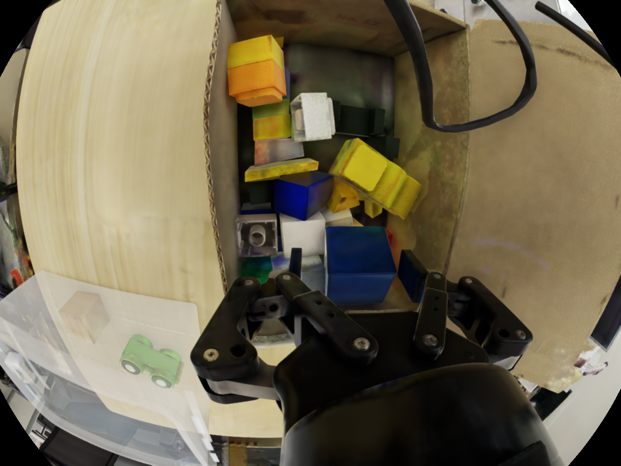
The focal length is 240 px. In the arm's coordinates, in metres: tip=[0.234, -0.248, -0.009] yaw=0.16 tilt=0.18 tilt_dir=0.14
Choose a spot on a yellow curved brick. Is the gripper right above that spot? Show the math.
Yellow curved brick: pixel (353, 163)
Where the gripper would land: (339, 239)
Offset right in the picture ≈ 0.001 m
Offset up in the picture ≈ 0.065 m
Picture right, in the arm's axes = (cos(yaw), sin(yaw)) = (cos(0.16), sin(0.16)) = (0.987, 0.159)
Picture up, in the arm's axes = (-sin(yaw), cos(yaw)) = (-0.159, 0.987)
Move = offset right * picture right + offset up * picture up = 0.001 * (0.987, 0.159) + 0.065 * (-0.159, 0.987) = (-0.009, 0.064) m
Goal = tip + move = (0.234, -0.248) + (-0.009, 0.064) = (0.225, -0.184) m
Length of the move = sqrt((-0.009)^2 + 0.064^2) = 0.065 m
Lined up (within 0.02 m)? 0.065 >= 0.02, so no
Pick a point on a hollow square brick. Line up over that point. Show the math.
Hollow square brick: pixel (259, 232)
Where the gripper would land: (339, 239)
Offset right in the picture ≈ -0.066 m
Offset up in the picture ≈ 0.011 m
Picture right, in the arm's axes = (cos(yaw), sin(yaw)) = (cos(0.16), sin(0.16)) = (0.987, 0.159)
Picture up, in the arm's axes = (-sin(yaw), cos(yaw)) = (-0.159, 0.987)
Move = offset right * picture right + offset up * picture up = -0.066 * (0.987, 0.159) + 0.011 * (-0.159, 0.987) = (-0.067, 0.000) m
Goal = tip + move = (0.234, -0.248) + (-0.067, 0.000) = (0.167, -0.248) m
Length of the move = sqrt((-0.067)^2 + 0.000^2) = 0.067 m
Already lined up (within 0.02 m)? 0.067 >= 0.02, so no
